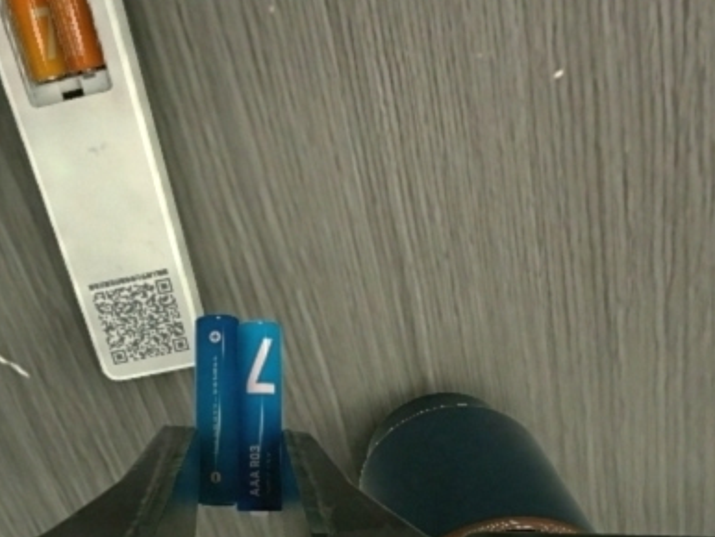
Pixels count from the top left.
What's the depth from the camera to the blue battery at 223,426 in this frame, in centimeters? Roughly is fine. The camera is 15 centimeters from the blue battery at 223,426.
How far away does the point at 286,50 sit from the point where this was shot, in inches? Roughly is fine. It's 8 inches away.
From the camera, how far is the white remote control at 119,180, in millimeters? About 198 millimeters from the camera.
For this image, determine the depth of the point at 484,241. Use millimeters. The camera is 243 millimeters from the point at 484,241.
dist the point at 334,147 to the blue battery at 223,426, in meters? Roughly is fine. About 0.11 meters apart.
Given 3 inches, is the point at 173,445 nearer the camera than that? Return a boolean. False
